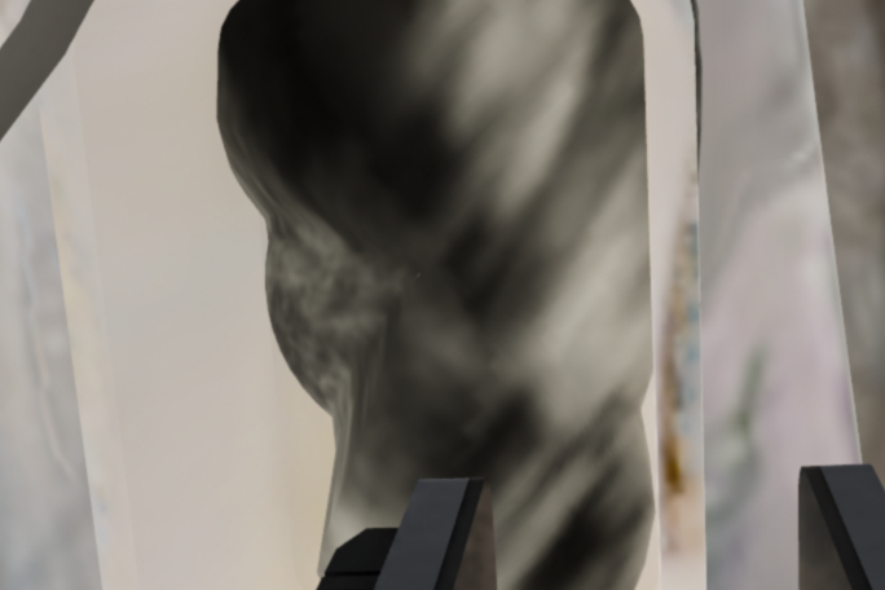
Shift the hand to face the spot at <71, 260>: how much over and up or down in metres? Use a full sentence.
To center the spot at <71, 260> on the tool axis, the gripper moves 0.077 m to the left and 0.018 m up.

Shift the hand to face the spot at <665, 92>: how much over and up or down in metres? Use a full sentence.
To center the spot at <665, 92> on the tool axis, the gripper moves 0.003 m to the right and 0.042 m up.

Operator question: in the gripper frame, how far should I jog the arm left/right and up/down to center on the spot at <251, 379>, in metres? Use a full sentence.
Aligning the claw with the spot at <251, 379> in gripper coordinates takes 0.064 m to the left and 0.011 m down.

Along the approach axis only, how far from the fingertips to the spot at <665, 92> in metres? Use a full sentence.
Only counting the approach direction, the spot at <665, 92> is forward of the fingertip plane by 0.056 m.

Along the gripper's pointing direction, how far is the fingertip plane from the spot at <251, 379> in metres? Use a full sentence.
Along the gripper's pointing direction, the spot at <251, 379> lies ahead of the fingertips by 0.106 m.

